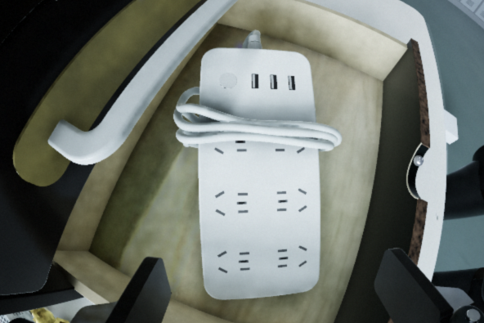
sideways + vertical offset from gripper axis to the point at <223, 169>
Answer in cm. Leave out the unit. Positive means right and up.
-3, 2
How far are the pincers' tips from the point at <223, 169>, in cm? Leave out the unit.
8
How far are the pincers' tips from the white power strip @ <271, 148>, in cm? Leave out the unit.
8
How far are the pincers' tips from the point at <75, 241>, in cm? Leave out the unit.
17
